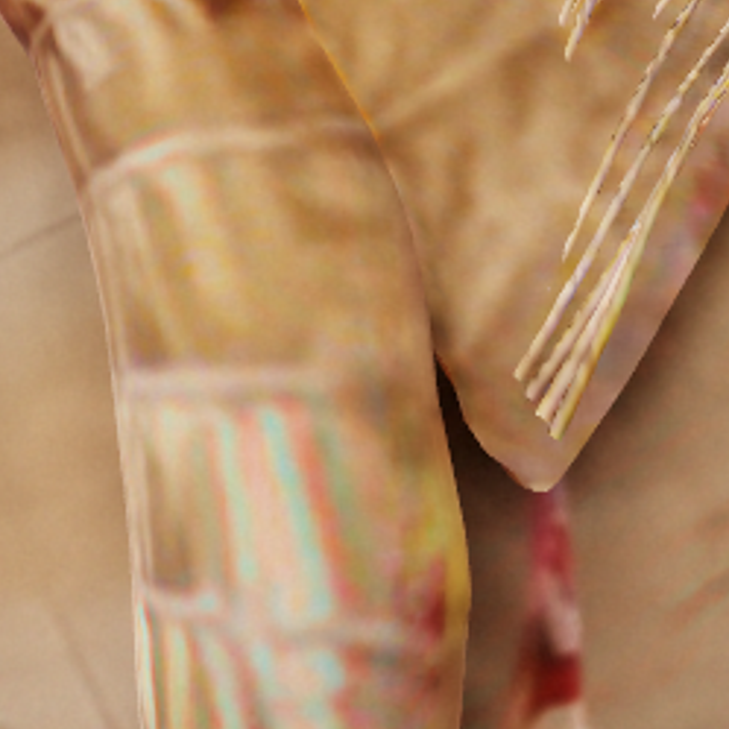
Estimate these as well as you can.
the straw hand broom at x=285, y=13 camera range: 8.7 centimeters
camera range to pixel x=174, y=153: 7.8 centimeters
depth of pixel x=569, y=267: 9.5 centimeters
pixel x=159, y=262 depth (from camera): 7.7 centimeters
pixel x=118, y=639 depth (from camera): 11.5 centimeters
